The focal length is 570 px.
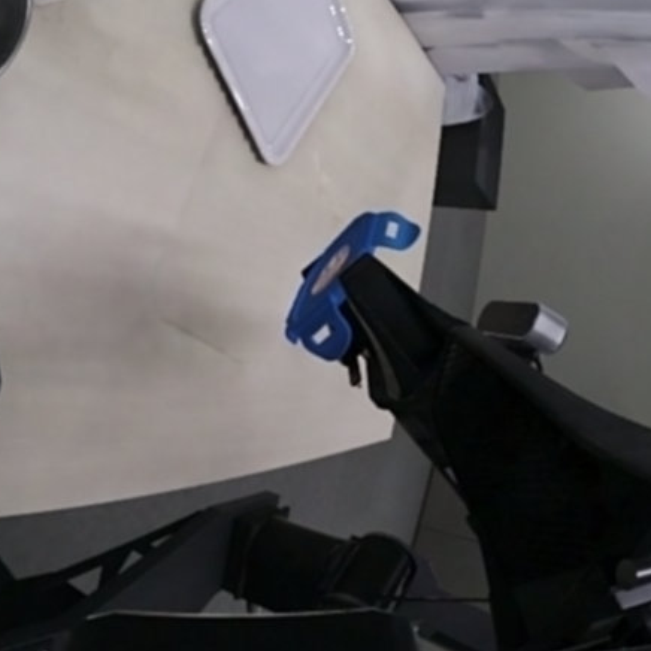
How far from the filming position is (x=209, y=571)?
53.5cm

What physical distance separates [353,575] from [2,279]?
0.395 meters

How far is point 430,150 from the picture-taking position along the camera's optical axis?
1.005 metres

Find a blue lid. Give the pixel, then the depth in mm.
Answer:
(318, 288), 340 mm

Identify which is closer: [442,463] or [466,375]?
[466,375]

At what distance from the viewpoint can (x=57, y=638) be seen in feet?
1.182

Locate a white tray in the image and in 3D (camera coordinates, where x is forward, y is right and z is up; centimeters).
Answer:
(266, 60), at (52.7, -5.5, 26.3)

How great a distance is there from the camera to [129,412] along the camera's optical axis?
1.480 ft

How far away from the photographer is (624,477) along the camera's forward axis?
69 millimetres

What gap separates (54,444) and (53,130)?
227 mm

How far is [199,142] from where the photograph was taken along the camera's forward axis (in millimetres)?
468

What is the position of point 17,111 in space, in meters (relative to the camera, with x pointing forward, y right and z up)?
(0.308, -0.194, 0.134)

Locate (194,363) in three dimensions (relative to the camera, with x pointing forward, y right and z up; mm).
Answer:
(517, -119, -36)

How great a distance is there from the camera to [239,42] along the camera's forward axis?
486 mm

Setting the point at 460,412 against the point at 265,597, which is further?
the point at 265,597

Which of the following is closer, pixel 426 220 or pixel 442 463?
pixel 442 463

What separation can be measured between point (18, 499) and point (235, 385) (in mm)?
261

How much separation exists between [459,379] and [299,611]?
49.3cm

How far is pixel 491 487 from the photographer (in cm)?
10.6
